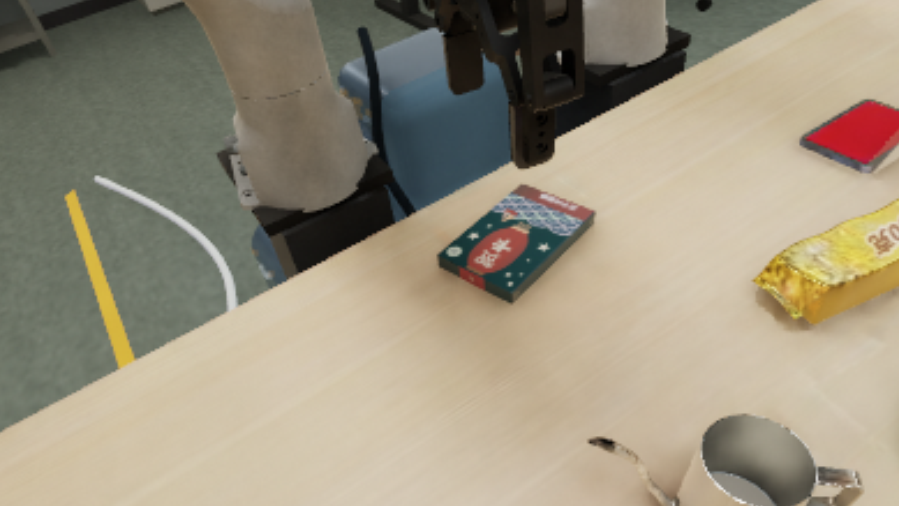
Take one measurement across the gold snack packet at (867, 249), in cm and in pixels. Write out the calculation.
Physical size ≈ 7.0 cm
Edge pixels: (853, 217), (886, 290)
Size in the image = √((886 - 853)² + (290 - 217)²) = 80 px
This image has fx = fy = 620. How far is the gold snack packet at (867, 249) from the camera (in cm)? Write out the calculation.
Distance from the camera = focal length × physical size / size in the image = 620 × 7.0 / 80 = 54.2 cm
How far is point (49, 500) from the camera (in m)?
0.516
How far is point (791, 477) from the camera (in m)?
0.401
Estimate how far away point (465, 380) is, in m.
0.543
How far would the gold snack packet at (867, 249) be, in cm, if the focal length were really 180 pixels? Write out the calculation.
Distance from the camera = focal length × physical size / size in the image = 180 × 7.0 / 80 = 15.8 cm
